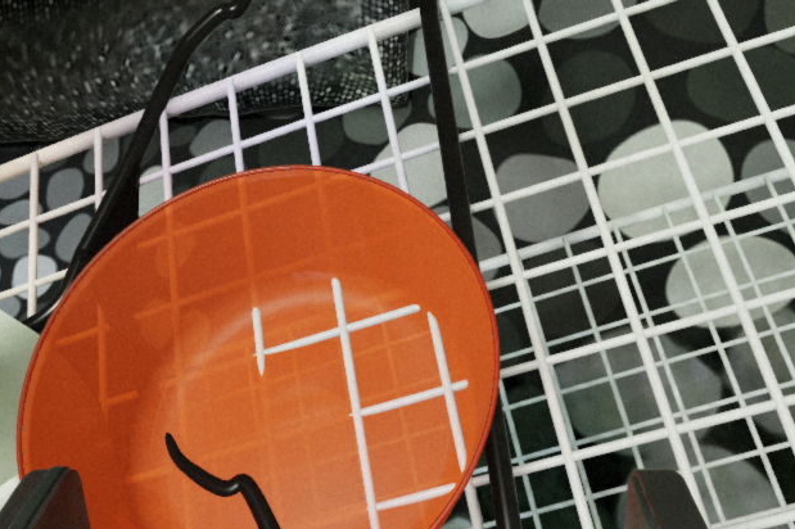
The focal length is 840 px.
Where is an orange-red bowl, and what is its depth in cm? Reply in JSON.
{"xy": [215, 260], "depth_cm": 24.7}
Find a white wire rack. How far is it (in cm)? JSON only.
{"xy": [769, 448], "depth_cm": 38.5}
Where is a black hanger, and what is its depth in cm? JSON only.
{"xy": [123, 200], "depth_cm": 29.1}
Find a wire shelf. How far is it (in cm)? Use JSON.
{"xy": [448, 8], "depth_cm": 29.1}
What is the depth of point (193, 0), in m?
0.703
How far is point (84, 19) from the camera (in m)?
0.725
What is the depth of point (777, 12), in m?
0.637
